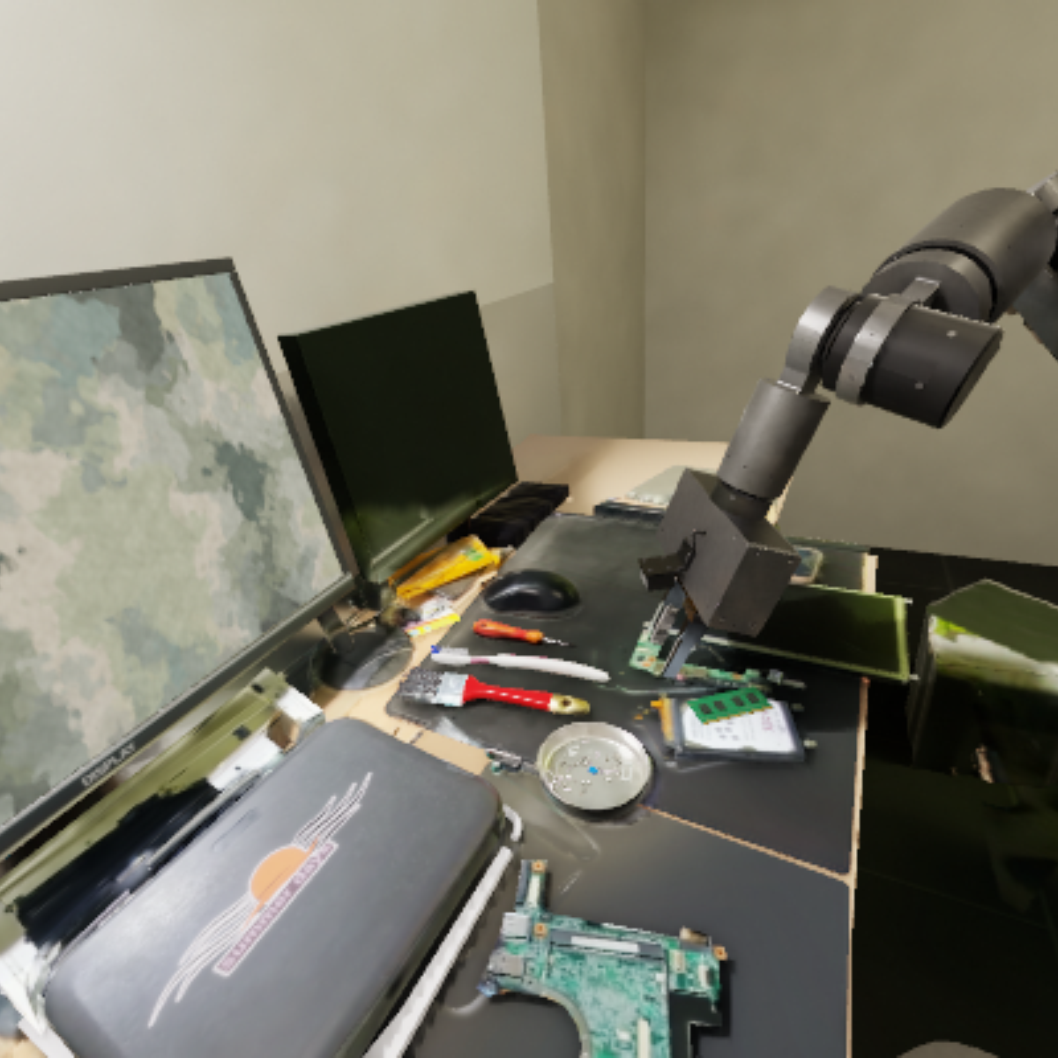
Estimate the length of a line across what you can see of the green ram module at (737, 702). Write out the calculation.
True span: about 6.7 cm
Opposite edges: (693, 713), (763, 697)
Span in pixels = sqrt((763 - 693)^2 + (713 - 697)^2) = 72 px
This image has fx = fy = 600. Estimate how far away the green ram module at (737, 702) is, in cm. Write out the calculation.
Distance = focal length * true span / span in pixels = 600 * 6.7 / 72 = 55.8 cm
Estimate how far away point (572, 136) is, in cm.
140.3
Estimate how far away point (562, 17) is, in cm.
128.0
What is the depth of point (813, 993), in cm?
34.8
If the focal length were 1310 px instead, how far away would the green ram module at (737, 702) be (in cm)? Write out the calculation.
Distance = focal length * true span / span in pixels = 1310 * 6.7 / 72 = 121.9 cm
